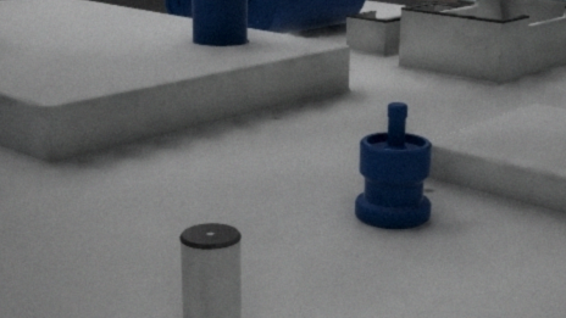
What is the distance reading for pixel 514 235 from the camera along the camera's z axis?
0.554 ft

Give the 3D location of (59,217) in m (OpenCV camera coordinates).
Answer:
(-0.042, 0.011, 0.178)

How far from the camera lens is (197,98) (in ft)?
0.765

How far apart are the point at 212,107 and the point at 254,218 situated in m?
0.067

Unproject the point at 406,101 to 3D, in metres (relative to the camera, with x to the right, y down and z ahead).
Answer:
(0.036, -0.017, 0.267)

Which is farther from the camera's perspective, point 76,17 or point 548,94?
point 76,17

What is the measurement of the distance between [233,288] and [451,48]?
0.197 meters

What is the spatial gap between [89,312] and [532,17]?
0.251 metres

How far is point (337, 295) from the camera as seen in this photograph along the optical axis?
14.5cm

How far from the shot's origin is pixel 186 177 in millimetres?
201

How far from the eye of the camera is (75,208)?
0.597 feet

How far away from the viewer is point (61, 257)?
15.9 centimetres

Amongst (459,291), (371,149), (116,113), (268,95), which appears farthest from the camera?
(268,95)

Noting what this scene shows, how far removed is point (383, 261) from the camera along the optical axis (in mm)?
158

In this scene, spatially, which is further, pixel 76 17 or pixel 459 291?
pixel 76 17

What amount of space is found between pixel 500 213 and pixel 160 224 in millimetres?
66

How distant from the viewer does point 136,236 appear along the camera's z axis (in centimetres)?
16.8
